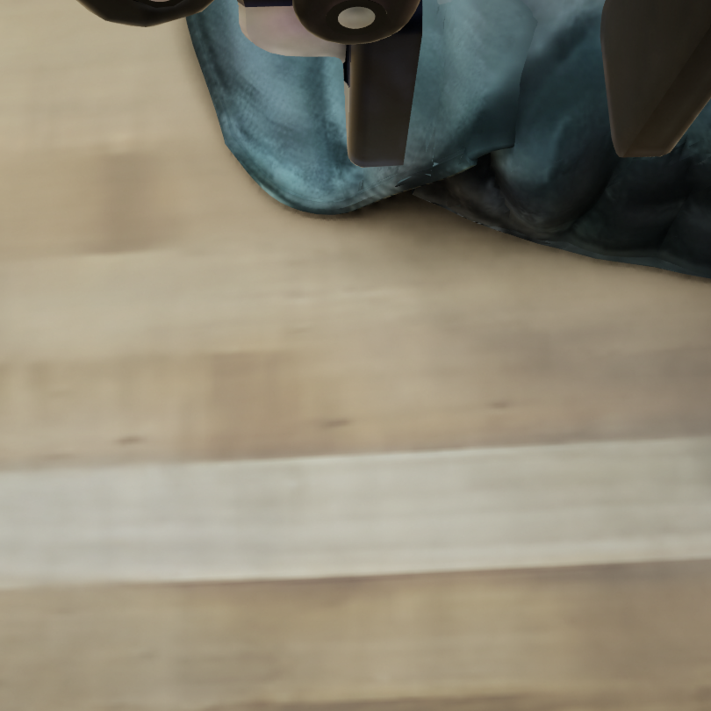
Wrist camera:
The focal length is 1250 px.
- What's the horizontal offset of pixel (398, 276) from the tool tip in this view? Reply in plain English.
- The lateral offset of pixel (398, 276) from the gripper fingertips is 0.4 cm to the left.
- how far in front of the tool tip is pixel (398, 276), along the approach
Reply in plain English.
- Moving straight along its axis, the tool tip reaches the level of pixel (398, 276) after 12.6 cm.
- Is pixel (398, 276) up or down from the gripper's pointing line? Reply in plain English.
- For pointing at pixel (398, 276), the required vertical shift in the gripper frame is up.
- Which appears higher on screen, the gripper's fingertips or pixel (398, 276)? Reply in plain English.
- In the image, the gripper's fingertips appear higher than pixel (398, 276).
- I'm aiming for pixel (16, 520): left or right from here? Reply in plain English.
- To grasp pixel (16, 520), the jaws have to slide left.
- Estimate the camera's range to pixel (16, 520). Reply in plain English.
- Seen from the camera, pixel (16, 520) lies at a depth of 28.7 cm.
